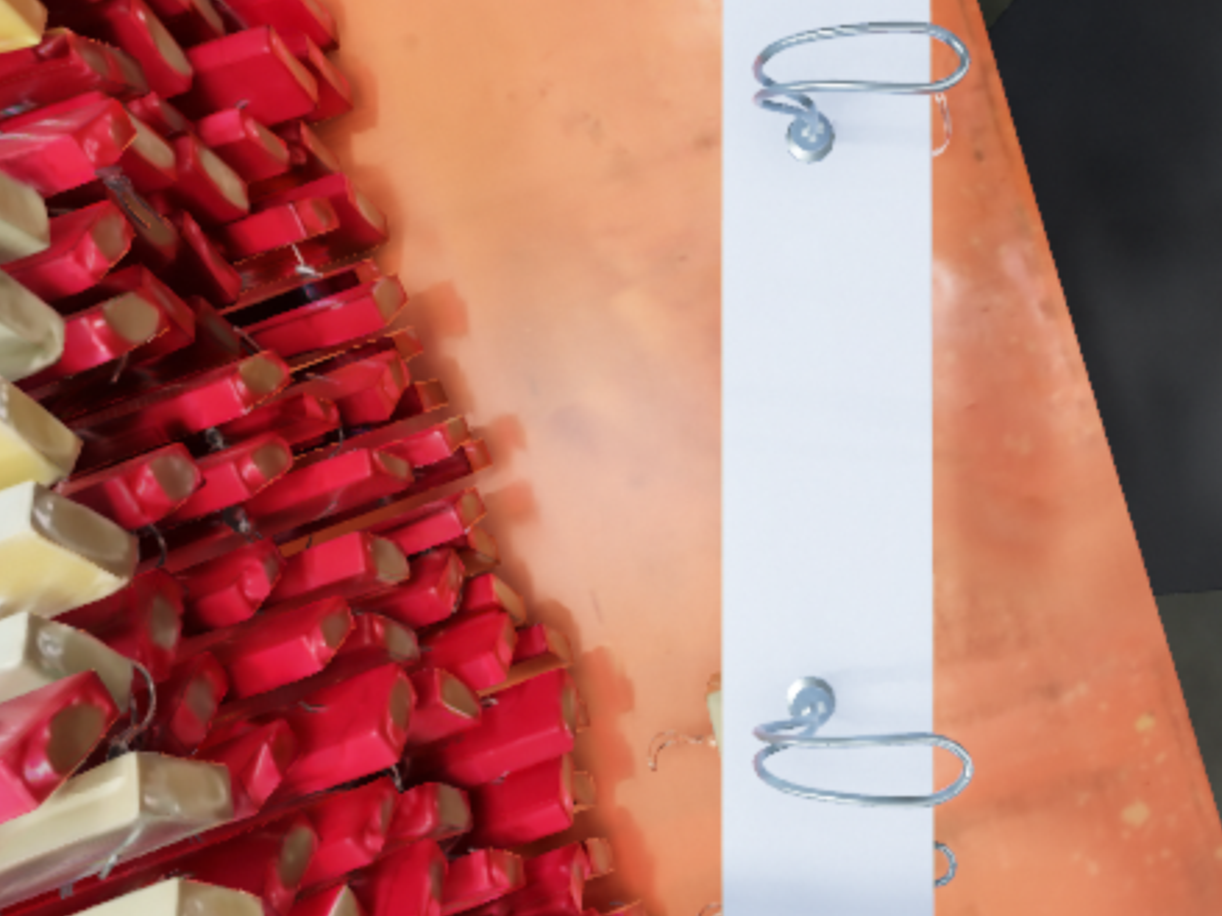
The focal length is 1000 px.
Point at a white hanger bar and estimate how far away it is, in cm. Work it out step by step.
Location: (811, 488)
Opposite edges: (721, 567), (932, 566)
Apparent size = √((932 − 721)² + (567 − 566)²) = 211 px
True size ≈ 3.4 cm
Distance from the camera = focal length × true size / apparent size = 1000 × 3.4 / 211 = 16.1 cm
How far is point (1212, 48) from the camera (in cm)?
95.2
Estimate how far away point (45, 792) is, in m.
0.218
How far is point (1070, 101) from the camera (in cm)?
95.6
